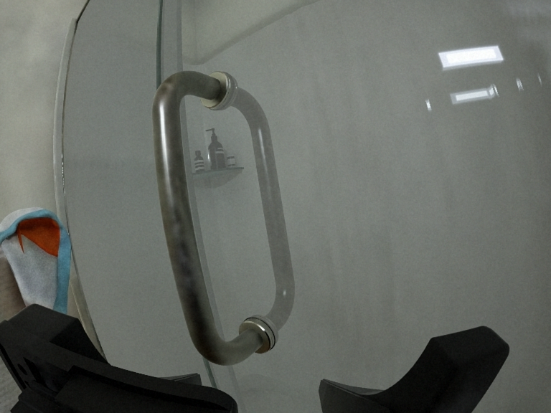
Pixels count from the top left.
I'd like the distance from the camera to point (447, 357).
roughly 1.5 inches
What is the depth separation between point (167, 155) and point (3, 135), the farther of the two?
roughly 13.9 inches
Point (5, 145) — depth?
roughly 19.8 inches
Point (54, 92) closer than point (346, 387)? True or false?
false
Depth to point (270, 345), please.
roughly 7.3 inches
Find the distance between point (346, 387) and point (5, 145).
roughly 40.8 inches
